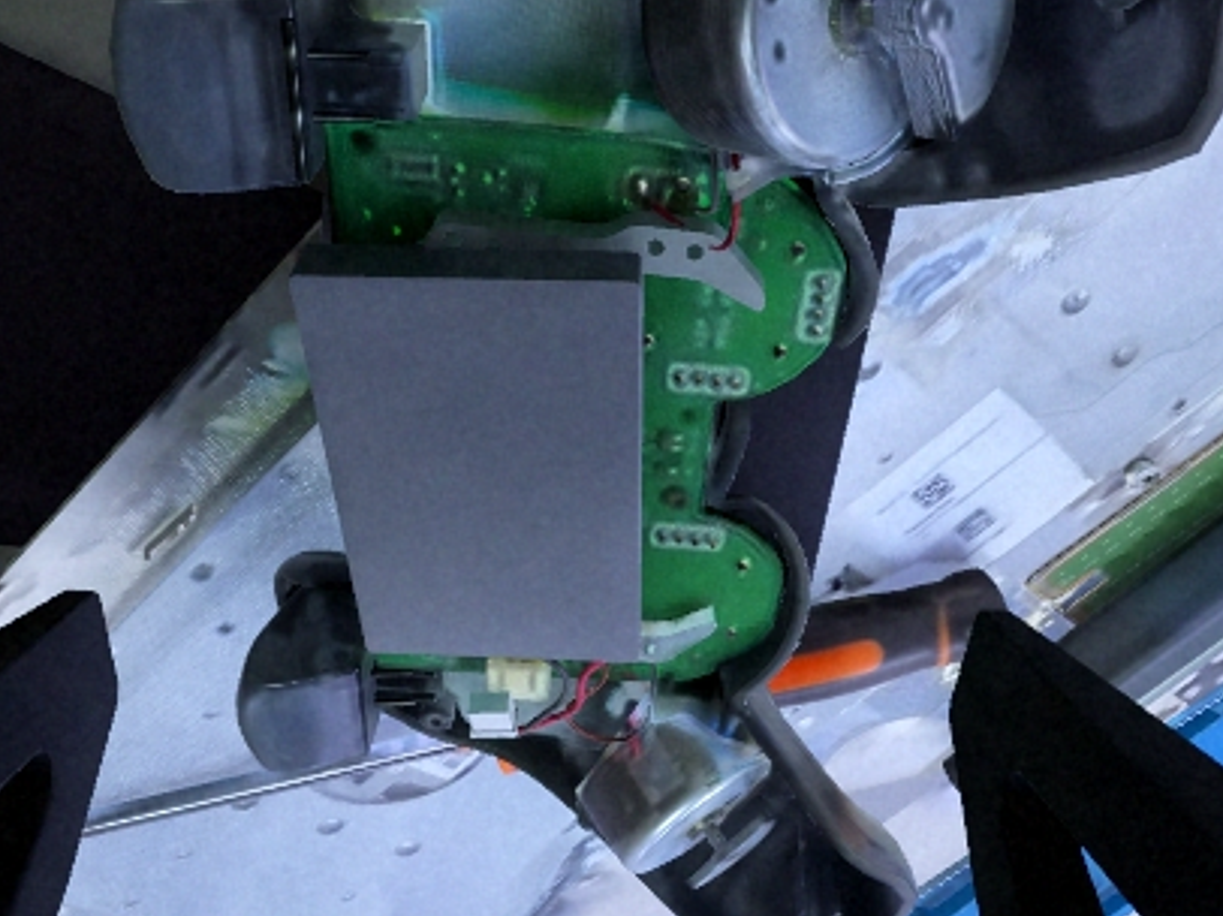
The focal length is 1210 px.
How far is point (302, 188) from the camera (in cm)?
93.9
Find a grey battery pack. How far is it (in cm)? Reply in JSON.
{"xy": [456, 465], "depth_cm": 13.2}
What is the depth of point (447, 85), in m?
0.121
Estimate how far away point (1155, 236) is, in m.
0.179
